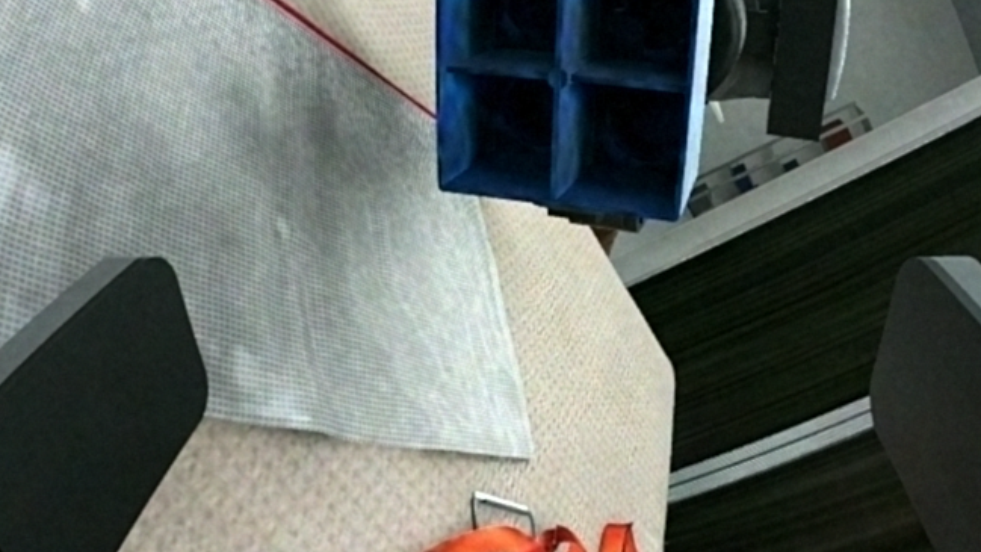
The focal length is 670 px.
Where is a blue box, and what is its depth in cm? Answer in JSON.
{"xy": [594, 130], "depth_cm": 18.9}
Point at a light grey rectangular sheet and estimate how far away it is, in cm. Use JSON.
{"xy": [290, 250], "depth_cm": 27.8}
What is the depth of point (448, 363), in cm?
35.3
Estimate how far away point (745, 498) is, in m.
0.575
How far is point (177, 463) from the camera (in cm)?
18.6
